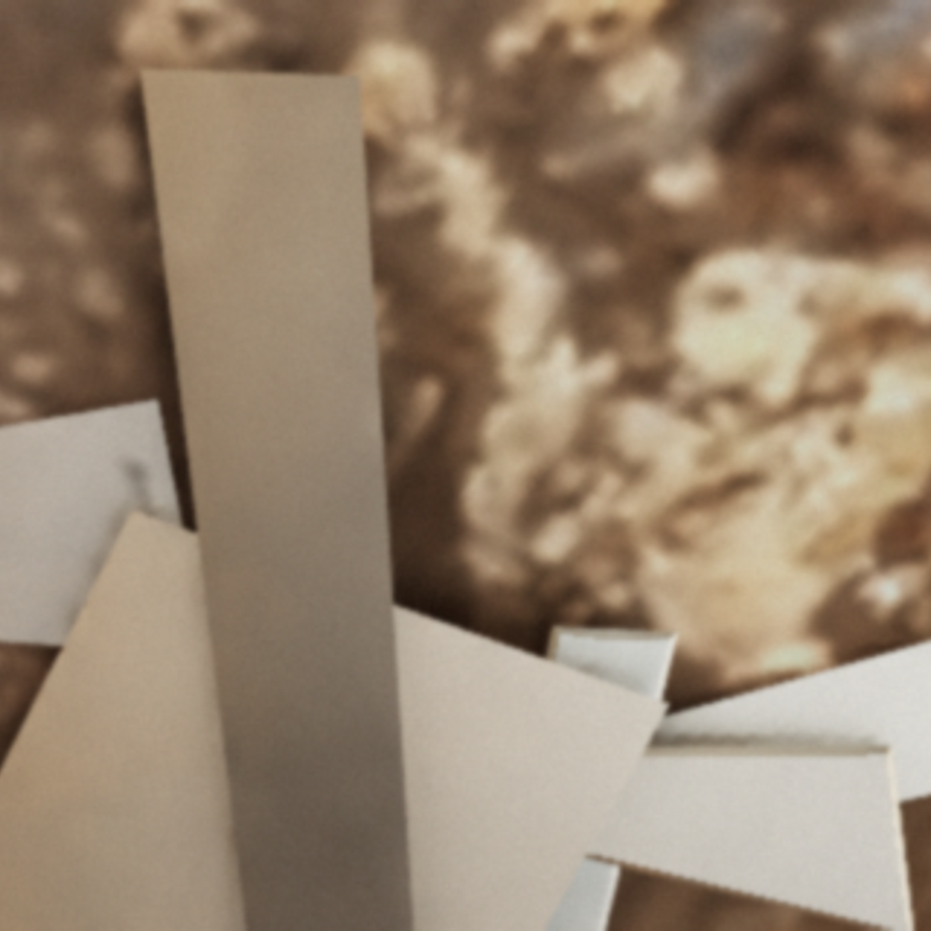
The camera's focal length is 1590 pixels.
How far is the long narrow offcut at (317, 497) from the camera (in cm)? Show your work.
Actual size ≈ 2.4 cm
Endpoints: (195, 505), (386, 493)
Size in the image = √((386 − 195)² + (505 − 493)²) = 191 px
Distance from the camera = focal length × actual size / size in the image = 1590 × 2.4 / 191 = 20.0 cm
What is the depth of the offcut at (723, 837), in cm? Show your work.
Actual size ≈ 4.5 cm
Endpoints: (594, 837), (901, 837)
Size in the image = 901 − 594 = 307 px
Distance from the camera = focal length × actual size / size in the image = 1590 × 4.5 / 307 = 23.3 cm
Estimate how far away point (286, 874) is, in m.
0.22
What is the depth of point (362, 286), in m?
0.18
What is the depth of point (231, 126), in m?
0.18
